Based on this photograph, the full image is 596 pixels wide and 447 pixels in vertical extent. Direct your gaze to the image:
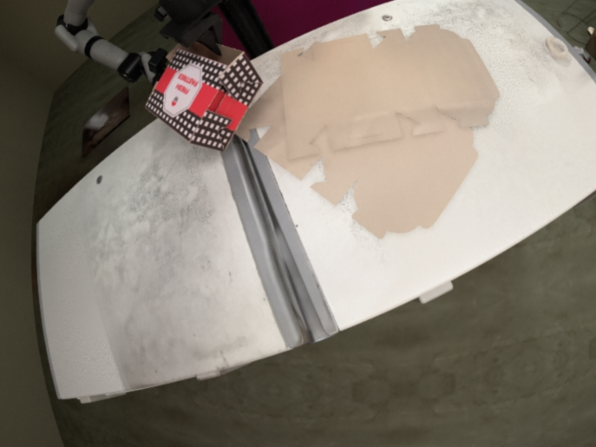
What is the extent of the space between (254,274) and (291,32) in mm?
1469

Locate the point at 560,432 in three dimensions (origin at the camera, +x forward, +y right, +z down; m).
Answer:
(0.775, 1.270, 1.013)

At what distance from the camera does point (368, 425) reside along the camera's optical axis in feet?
3.60

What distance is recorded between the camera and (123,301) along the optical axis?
23.10 inches

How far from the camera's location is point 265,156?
0.56 metres

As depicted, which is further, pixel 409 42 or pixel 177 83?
pixel 409 42

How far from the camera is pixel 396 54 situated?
536 mm

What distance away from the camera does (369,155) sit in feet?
1.64

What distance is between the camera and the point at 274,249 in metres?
0.52

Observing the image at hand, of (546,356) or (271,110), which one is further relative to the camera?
(546,356)

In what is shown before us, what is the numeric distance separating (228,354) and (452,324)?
102.3 cm

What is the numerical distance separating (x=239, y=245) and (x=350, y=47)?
0.48m

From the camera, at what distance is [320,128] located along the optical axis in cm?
53.9

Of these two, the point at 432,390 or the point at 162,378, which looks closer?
the point at 162,378

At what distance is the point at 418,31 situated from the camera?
0.54 metres

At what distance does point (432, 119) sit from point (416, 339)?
99.0cm

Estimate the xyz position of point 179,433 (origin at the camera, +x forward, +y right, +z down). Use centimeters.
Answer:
(132.4, -68.7, 120.5)
